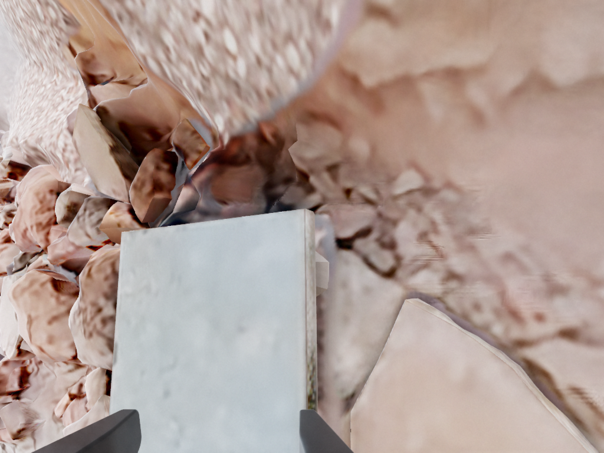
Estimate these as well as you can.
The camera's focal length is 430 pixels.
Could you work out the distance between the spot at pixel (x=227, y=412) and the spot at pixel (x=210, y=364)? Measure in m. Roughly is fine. Approximately 0.02 m
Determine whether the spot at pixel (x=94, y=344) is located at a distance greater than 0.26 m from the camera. No
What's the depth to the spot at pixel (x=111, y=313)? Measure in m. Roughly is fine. Approximately 0.20 m
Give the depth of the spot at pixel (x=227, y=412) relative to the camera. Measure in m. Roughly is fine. Approximately 0.15 m
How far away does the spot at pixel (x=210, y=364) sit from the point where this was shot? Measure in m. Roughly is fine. Approximately 0.16 m
